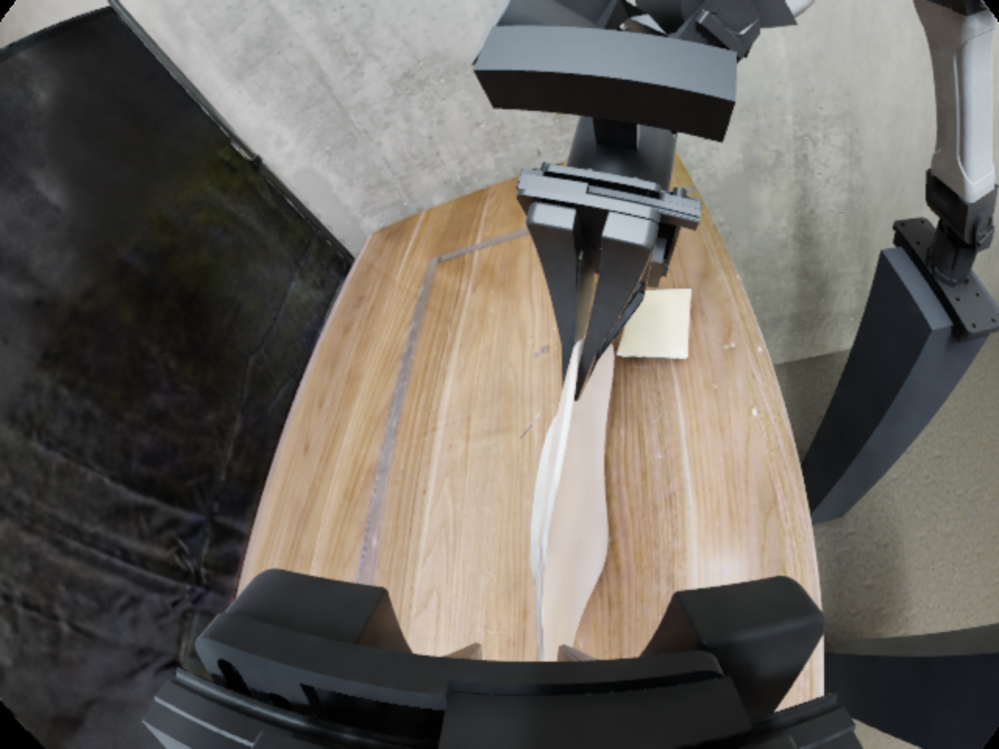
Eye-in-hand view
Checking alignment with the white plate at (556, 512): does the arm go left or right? My answer: right.
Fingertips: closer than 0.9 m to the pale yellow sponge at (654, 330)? yes
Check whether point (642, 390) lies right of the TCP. yes
